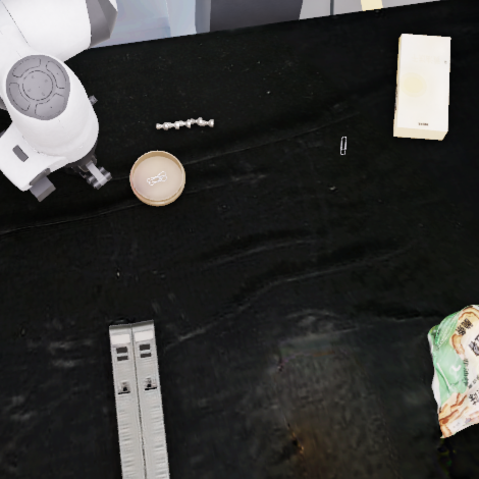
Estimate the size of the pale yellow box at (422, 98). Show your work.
Physical size: about 15.3 cm
Opposite edges: (420, 138), (426, 35)
Size in the image = sqrt((426 - 420)^2 + (138 - 35)^2) = 103 px
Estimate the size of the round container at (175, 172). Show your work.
Physical size: about 7.7 cm
Opposite edges: (138, 159), (177, 198)
Size in the image = sqrt((177 - 138)^2 + (198 - 159)^2) = 55 px
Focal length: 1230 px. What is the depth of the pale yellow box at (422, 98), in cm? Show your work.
Depth = focal length * physical size / size in the image = 1230 * 15.3 / 103 = 182.7 cm
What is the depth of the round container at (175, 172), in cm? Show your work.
Depth = focal length * physical size / size in the image = 1230 * 7.7 / 55 = 172.2 cm
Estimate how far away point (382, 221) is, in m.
1.722
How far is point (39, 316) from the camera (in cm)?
165.0
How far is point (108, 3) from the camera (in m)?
1.394
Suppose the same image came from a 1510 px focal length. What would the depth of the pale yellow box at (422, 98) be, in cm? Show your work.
Depth = focal length * physical size / size in the image = 1510 * 15.3 / 103 = 224.3 cm
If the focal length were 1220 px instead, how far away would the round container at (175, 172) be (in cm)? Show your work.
Depth = focal length * physical size / size in the image = 1220 * 7.7 / 55 = 170.8 cm
